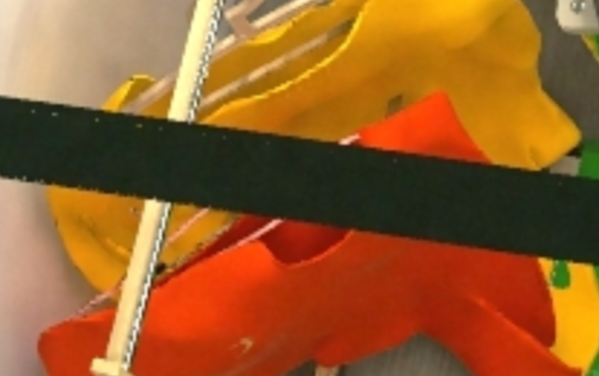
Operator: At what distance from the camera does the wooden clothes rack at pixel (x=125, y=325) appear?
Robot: The wooden clothes rack at pixel (x=125, y=325) sits about 3.86 m away.
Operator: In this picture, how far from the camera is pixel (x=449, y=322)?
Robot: It's roughly 4.37 m from the lens.
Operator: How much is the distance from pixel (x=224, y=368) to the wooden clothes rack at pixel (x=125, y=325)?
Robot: 0.36 m or so.
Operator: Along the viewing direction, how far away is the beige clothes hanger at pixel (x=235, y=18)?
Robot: Somewhere near 4.02 m.
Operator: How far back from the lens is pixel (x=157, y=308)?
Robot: Close to 4.09 m.
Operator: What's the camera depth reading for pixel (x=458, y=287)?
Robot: Close to 4.31 m.
